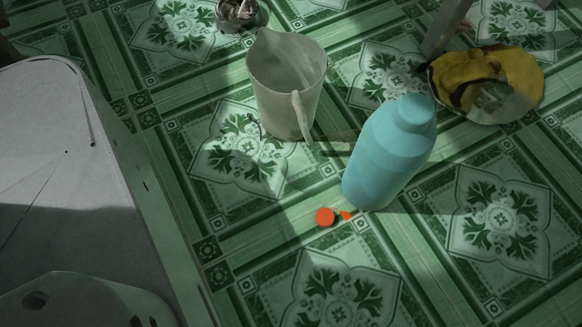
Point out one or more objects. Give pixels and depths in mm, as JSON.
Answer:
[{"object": "teal bottle", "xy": [401, 123], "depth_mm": 393}, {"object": "plastic pitcher", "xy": [285, 107], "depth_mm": 535}]

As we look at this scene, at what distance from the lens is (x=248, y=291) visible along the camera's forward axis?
0.543m

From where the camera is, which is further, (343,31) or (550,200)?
(343,31)

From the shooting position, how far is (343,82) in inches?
27.33

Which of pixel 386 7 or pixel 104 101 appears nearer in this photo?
pixel 104 101

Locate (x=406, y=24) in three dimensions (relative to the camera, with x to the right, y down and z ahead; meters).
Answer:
(0.235, -0.283, 0.755)

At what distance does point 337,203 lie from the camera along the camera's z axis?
1.968 ft

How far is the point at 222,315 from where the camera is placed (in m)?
0.530

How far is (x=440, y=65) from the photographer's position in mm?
677

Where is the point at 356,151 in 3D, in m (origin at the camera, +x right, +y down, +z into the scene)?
(0.086, -0.015, 0.484)

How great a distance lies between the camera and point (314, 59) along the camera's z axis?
0.566 m

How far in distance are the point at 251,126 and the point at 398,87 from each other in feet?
0.928

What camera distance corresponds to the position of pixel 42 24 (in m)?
0.732

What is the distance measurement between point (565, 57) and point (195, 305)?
0.810 metres

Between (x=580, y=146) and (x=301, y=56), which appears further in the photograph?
(x=580, y=146)

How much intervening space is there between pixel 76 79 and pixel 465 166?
1.916ft

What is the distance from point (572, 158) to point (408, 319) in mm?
410

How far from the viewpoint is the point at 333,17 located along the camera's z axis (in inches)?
29.82
